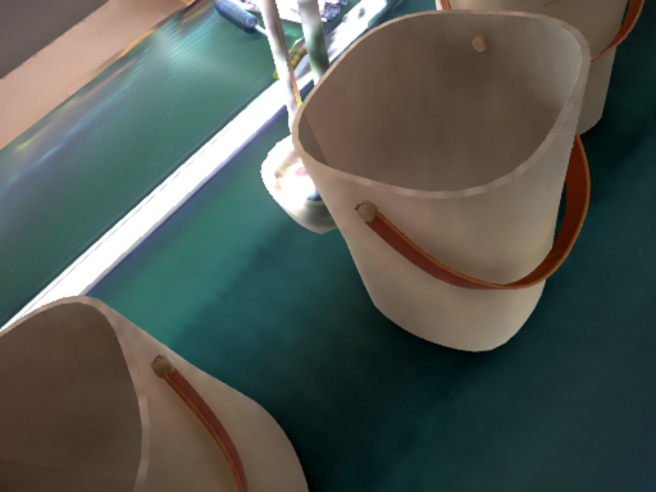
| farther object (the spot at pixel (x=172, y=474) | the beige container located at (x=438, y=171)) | the beige container located at (x=438, y=171) |
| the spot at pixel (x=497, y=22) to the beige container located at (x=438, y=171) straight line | 107 millimetres |
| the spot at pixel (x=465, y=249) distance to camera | 164 millimetres |
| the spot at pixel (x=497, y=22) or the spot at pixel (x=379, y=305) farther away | the spot at pixel (x=379, y=305) |
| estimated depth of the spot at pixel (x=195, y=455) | 145 millimetres |
